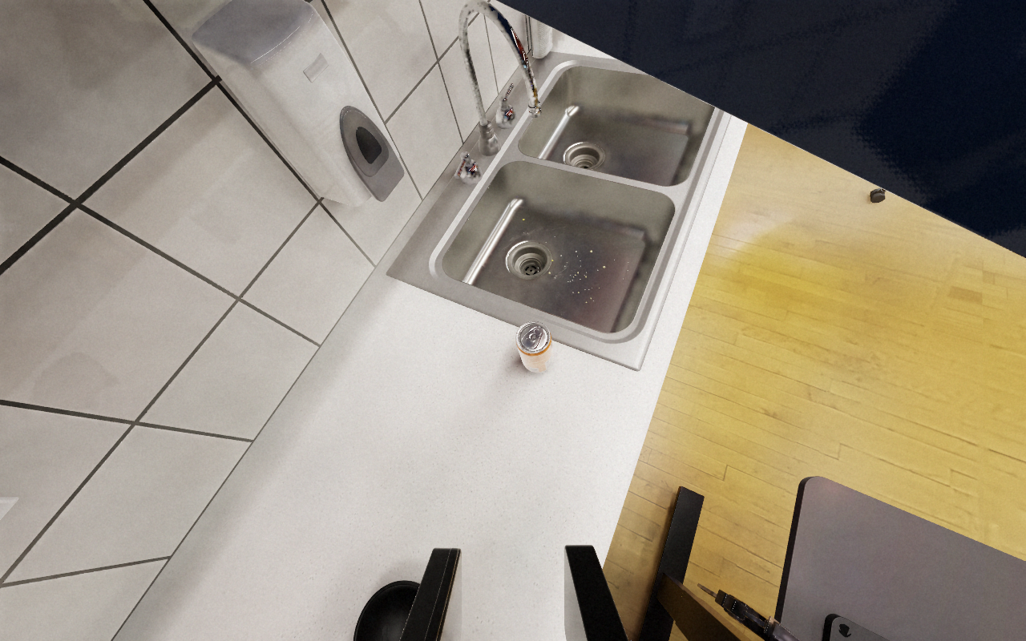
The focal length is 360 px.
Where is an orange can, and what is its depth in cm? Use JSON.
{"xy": [542, 353], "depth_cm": 55.6}
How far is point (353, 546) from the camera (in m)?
0.563
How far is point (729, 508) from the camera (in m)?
1.237
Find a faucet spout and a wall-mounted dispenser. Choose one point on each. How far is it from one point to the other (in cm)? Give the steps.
Faucet spout: pixel (526, 73), depth: about 58.5 cm
Wall-mounted dispenser: pixel (360, 147), depth: about 52.0 cm
Gap across the image: about 28.7 cm
Depth gap = 58.5 - 52.0 = 6.5 cm
Straight-line distance = sqrt(gap across the image^2 + depth gap^2) = sqrt(28.7^2 + 6.5^2) = 29.4 cm
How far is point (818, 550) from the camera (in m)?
0.444
